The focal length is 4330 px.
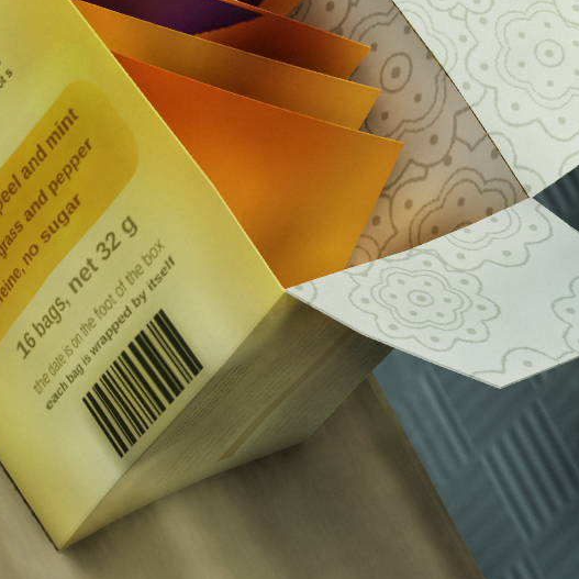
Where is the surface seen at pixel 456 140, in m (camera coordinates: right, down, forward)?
(0.029, -0.026, 0.764)

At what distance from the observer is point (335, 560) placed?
79.3 centimetres

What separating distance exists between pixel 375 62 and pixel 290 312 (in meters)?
0.071

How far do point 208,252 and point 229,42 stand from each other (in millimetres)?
60

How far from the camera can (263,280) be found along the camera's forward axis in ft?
2.324

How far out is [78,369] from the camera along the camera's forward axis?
741 mm

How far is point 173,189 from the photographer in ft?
2.351

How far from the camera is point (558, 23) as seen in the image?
764 mm

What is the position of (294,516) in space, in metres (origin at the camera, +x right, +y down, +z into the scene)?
(0.001, 0.042, 0.794)

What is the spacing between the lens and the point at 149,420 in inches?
28.82

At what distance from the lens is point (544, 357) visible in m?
0.709

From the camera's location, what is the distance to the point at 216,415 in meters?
0.748

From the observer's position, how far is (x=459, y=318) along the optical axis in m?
0.714

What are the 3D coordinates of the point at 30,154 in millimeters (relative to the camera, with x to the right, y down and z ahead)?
(-44, -23, 736)
